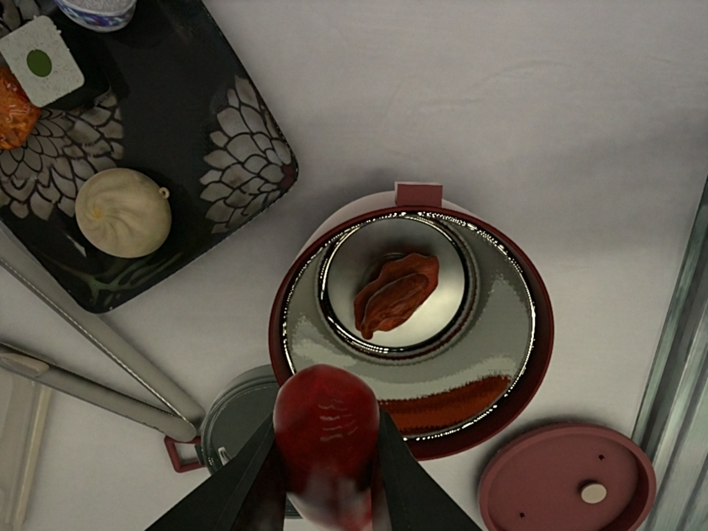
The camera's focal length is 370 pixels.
Operator: I need to know: is the square rice block at (48, 68) over 500 mm from the camera?
[A] Yes
[B] No
Robot: B
Operator: What is the true 3D distance from the square rice block at (48, 68) to the red sausage at (332, 432)?
[A] 141 mm
[B] 267 mm
[C] 75 mm
Robot: B
Operator: The red sausage at (332, 432) and point (669, 322): which is further from the camera?
[A] the red sausage at (332, 432)
[B] point (669, 322)
Robot: B
